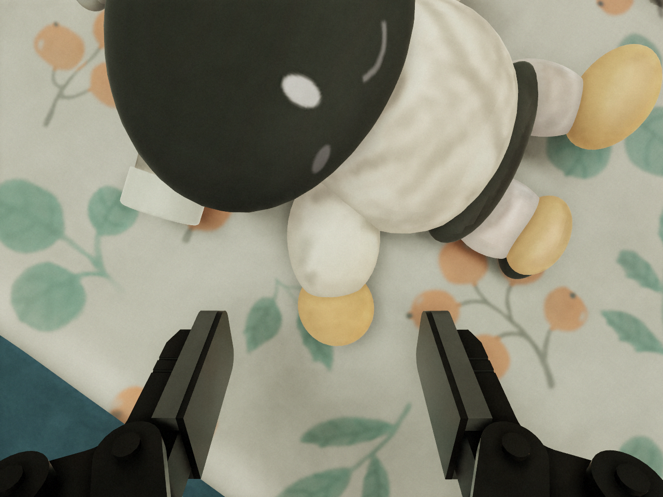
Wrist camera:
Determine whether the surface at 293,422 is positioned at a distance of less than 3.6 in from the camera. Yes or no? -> no
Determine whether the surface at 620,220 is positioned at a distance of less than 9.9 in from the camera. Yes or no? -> yes
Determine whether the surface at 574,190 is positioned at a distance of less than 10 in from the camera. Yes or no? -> yes
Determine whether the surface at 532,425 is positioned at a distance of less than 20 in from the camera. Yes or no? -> yes
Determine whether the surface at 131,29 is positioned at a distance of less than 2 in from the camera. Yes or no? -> no
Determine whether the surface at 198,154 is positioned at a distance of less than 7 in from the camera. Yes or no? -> yes
